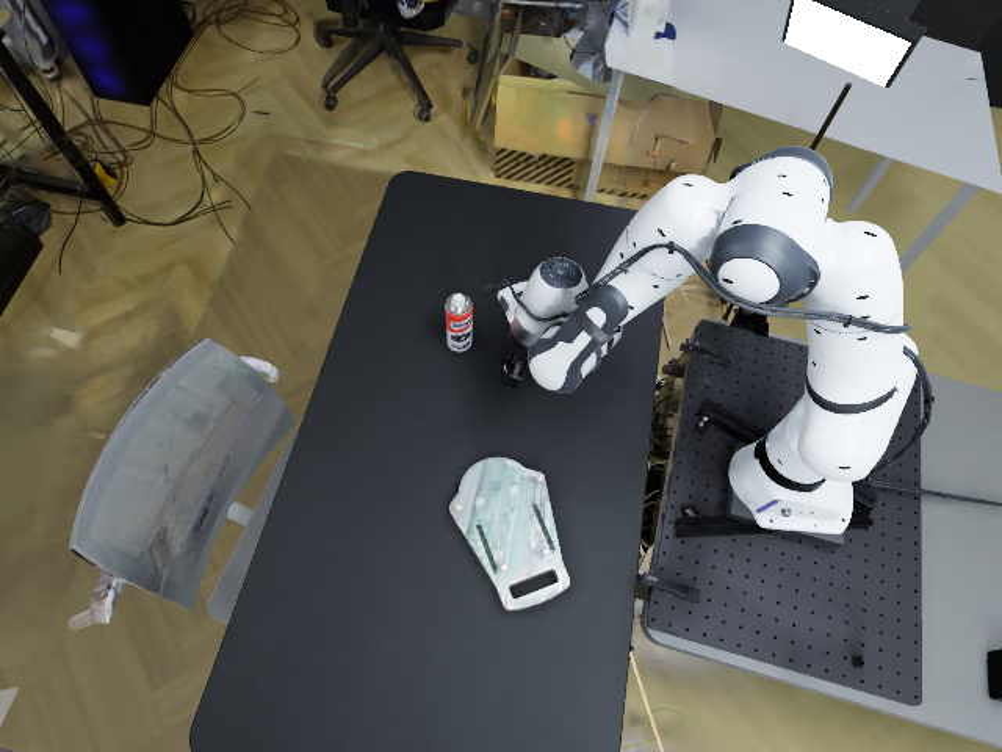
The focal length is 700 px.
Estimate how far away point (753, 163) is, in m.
0.86
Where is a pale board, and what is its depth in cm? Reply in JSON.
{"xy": [503, 535], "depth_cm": 126.9}
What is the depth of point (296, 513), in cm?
129.2
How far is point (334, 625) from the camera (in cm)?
120.2
